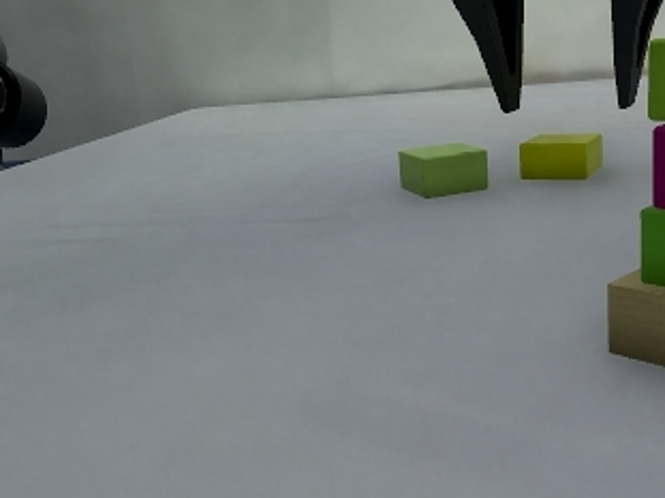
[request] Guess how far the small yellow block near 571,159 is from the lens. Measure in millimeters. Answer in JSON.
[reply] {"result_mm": 340}
